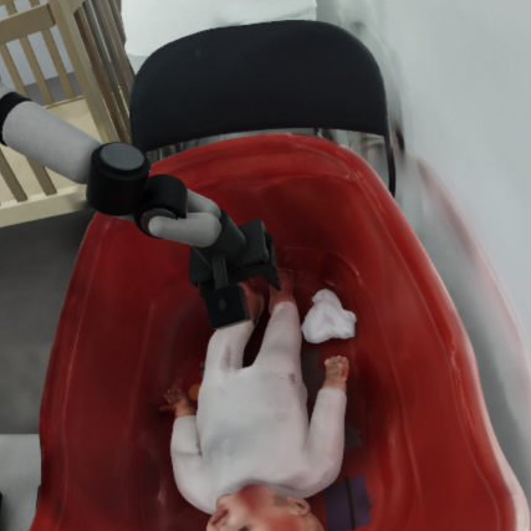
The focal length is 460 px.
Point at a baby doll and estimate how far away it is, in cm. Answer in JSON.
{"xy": [255, 480], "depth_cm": 47.7}
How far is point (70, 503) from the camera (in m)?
0.427
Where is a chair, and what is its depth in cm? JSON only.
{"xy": [266, 59], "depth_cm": 72.3}
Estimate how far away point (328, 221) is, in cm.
71.3
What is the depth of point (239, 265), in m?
0.534
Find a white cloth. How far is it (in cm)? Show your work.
Location: (321, 326)
Edge pixels: (304, 318), (350, 311)
Size in the image = sqrt((350 - 304)**2 + (318 - 311)**2) = 47 px
Physical size ~ 7.2 cm
Depth = focal length * physical size / size in the image = 460 * 7.2 / 47 = 70.5 cm
